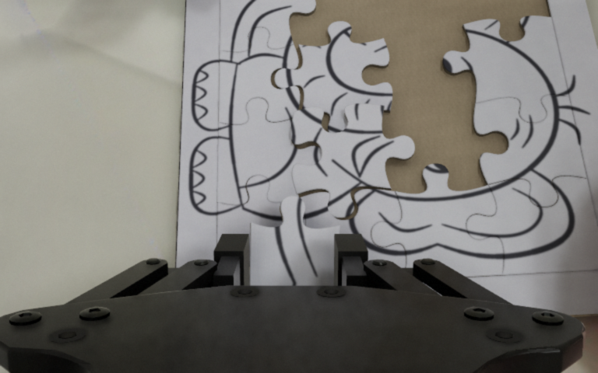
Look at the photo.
the point at [0, 329] distance to camera (centimetres) ... 9.7
the point at [283, 13] depth value (centimetres) ... 22.6
measured distance the point at [271, 263] to the point at [572, 232] (centimetres) ... 8.7
nearer to lens (the point at [135, 272] / the point at [572, 232]) ... point at [135, 272]
